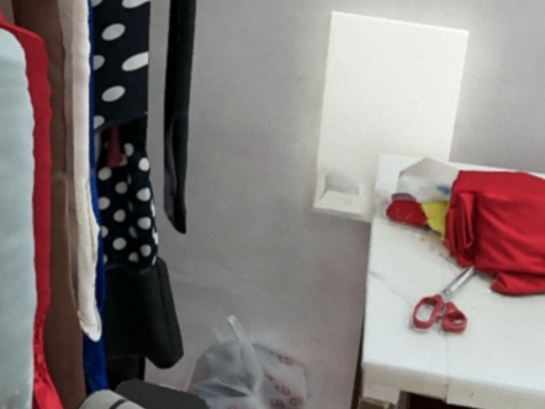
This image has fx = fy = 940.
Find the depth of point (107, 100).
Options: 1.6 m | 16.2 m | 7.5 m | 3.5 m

1.6 m

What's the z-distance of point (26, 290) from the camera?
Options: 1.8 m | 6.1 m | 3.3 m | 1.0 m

1.0 m

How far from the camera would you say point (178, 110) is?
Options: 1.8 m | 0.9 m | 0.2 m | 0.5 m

1.8 m

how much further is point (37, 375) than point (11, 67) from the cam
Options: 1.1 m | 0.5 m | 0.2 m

0.2 m

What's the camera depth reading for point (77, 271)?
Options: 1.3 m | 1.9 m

1.3 m

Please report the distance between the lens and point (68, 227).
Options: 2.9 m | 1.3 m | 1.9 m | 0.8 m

1.3 m

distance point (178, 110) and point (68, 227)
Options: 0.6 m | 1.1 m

0.6 m

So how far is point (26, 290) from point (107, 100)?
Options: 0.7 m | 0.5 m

0.7 m

